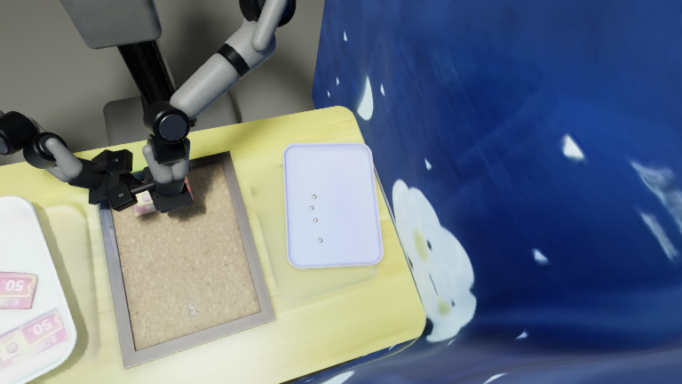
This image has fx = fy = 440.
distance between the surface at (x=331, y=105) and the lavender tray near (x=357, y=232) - 0.45 meters
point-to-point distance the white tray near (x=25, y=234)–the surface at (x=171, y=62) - 1.23 meters
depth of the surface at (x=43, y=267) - 0.90 meters
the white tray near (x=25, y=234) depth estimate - 0.92 meters
